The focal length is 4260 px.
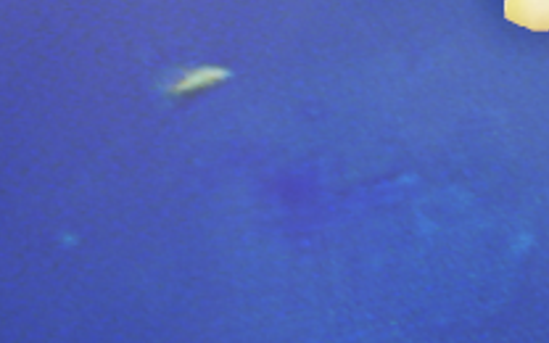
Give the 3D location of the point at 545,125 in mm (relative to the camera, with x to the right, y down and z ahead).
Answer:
(41, -7, 651)

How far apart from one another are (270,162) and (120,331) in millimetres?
45

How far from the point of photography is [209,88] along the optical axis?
2.138 feet

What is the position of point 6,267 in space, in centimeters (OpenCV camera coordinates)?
(-3.9, 1.4, 61.6)

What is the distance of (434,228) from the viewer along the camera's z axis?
0.630 m

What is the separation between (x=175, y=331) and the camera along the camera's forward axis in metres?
0.609

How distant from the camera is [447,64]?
661 mm

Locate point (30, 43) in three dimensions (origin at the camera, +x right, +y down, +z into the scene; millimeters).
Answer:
(-38, -20, 657)

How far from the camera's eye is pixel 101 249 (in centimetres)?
62.1

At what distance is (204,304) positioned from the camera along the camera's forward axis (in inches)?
24.15

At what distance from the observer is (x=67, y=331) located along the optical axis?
23.89 inches

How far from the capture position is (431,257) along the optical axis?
2.051ft

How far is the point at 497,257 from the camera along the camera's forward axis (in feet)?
2.055
